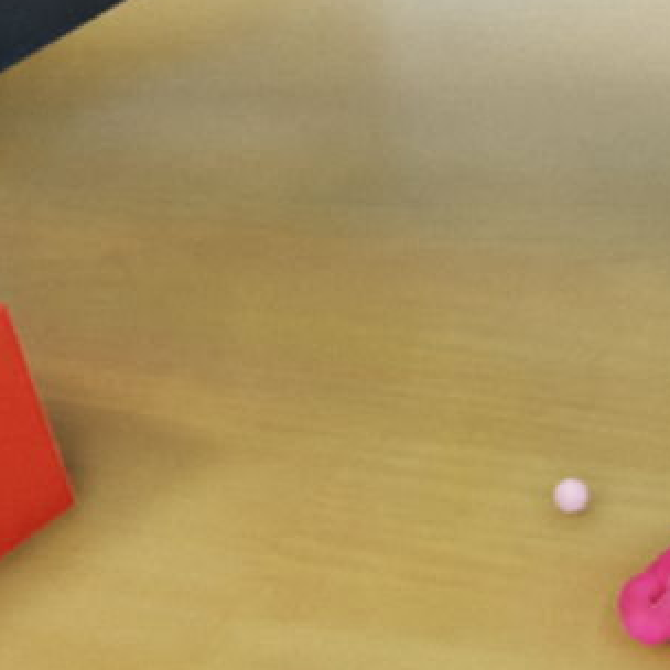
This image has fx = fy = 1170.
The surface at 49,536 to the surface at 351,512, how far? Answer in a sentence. The surface at 49,536 and the surface at 351,512 are 7.1 centimetres apart.
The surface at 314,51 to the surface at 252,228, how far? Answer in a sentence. The surface at 314,51 and the surface at 252,228 are 19.0 centimetres apart.
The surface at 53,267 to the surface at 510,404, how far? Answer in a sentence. The surface at 53,267 and the surface at 510,404 are 18.1 centimetres apart.
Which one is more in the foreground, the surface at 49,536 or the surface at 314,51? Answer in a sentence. In the comparison between the surface at 49,536 and the surface at 314,51, the closer to the camera is the surface at 49,536.
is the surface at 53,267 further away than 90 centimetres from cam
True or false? false
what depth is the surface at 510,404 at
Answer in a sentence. The camera is separated from the surface at 510,404 by 29.2 centimetres.
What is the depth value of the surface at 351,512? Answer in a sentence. The distance between the lens and the surface at 351,512 is 26.4 centimetres.
